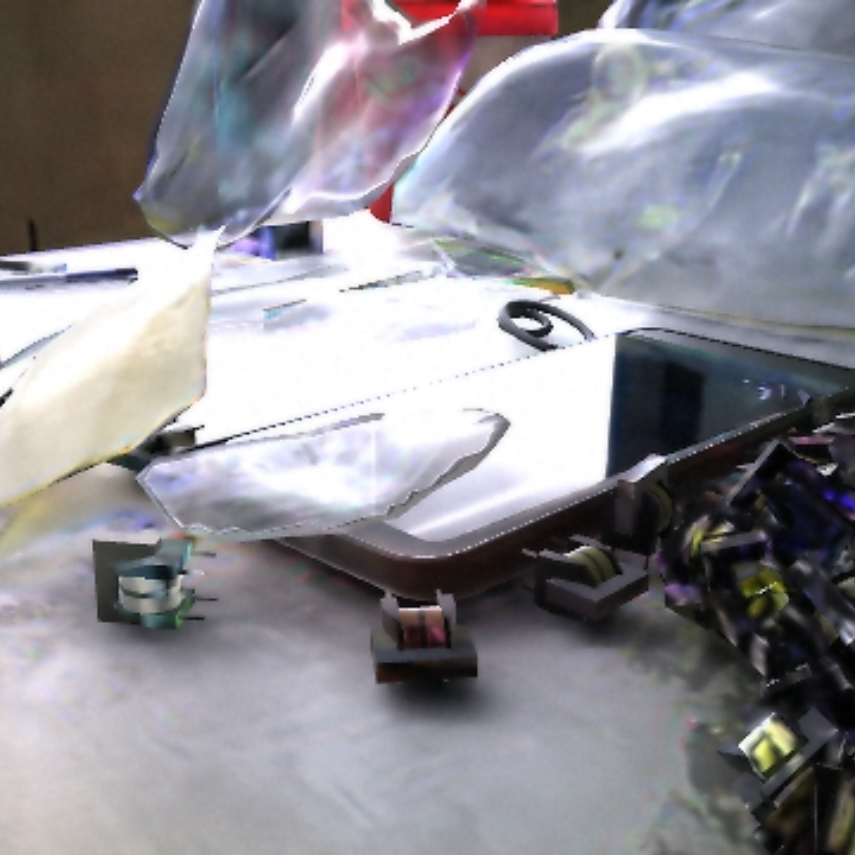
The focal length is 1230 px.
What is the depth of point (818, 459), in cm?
25.1
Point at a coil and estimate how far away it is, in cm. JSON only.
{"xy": [138, 578], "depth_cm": 19.5}
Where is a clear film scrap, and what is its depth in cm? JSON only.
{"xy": [383, 471], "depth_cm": 22.8}
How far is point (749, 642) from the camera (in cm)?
17.5
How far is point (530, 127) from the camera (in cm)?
49.5
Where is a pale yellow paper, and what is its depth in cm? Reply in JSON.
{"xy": [103, 371], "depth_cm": 22.9}
